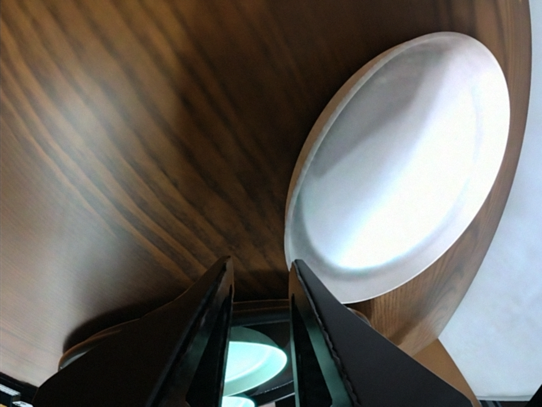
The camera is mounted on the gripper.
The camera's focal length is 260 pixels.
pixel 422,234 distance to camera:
188 millimetres.
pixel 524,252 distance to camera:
246 millimetres.
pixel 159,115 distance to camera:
84 millimetres.
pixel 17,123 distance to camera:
61 millimetres.
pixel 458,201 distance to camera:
179 millimetres.
